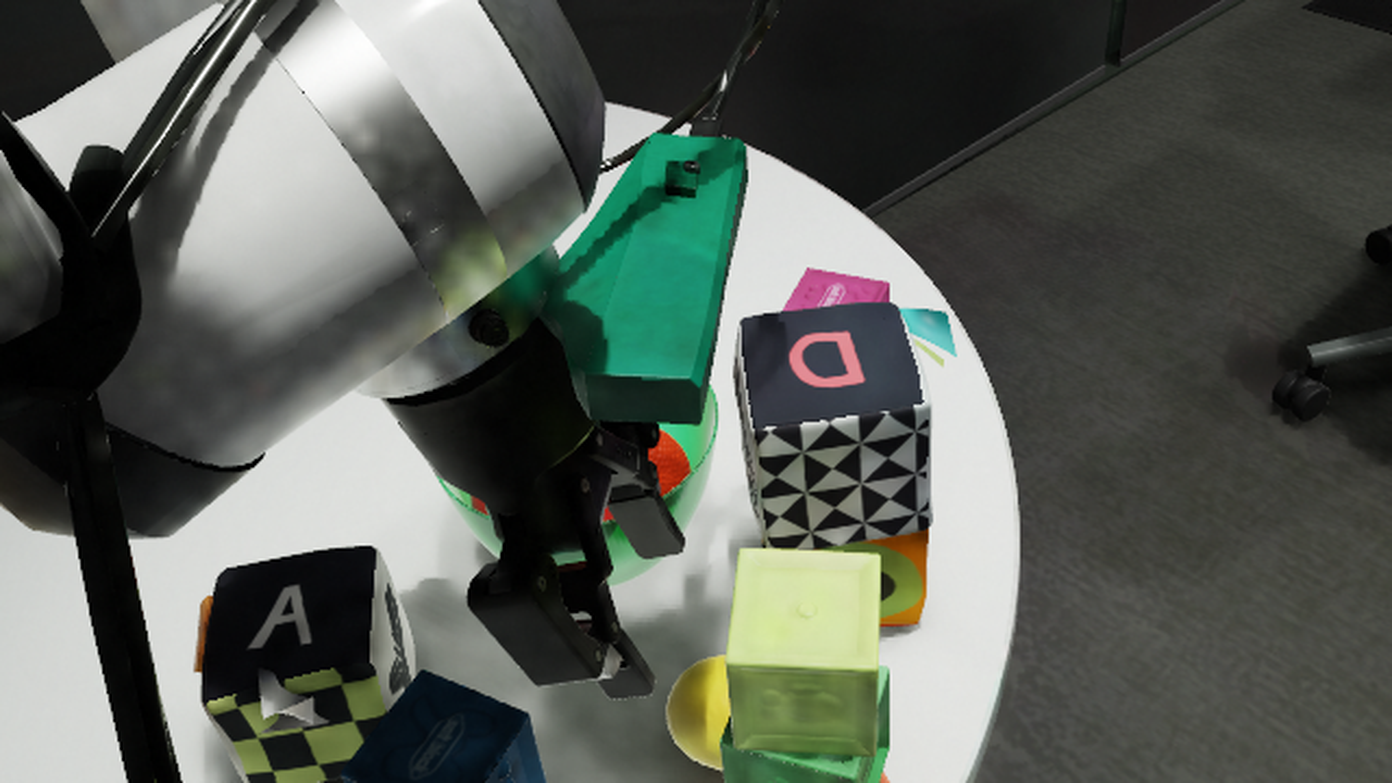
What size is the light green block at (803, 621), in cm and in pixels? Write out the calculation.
Physical span ≈ 7.5 cm
Edges: (798, 752), (806, 550)
Span in pixels = √((806 - 798)² + (752 - 550)²) = 202 px
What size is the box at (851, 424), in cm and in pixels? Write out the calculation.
Physical span ≈ 11.0 cm
Edges: (837, 304), (865, 541)
Span in pixels = √((865 - 837)² + (541 - 304)²) = 239 px
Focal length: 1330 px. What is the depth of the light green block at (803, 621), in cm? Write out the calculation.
Depth = focal length · physical span / span in pixels = 1330 · 7.5 / 202 = 49.4 cm
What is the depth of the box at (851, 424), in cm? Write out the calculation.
Depth = focal length · physical span / span in pixels = 1330 · 11.0 / 239 = 61.2 cm
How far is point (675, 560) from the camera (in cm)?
72.3
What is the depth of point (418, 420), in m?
0.456
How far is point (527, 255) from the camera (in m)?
0.340
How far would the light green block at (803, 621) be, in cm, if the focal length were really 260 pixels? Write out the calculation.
Depth = focal length · physical span / span in pixels = 260 · 7.5 / 202 = 9.7 cm
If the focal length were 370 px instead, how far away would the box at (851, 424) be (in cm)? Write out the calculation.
Depth = focal length · physical span / span in pixels = 370 · 11.0 / 239 = 17.0 cm
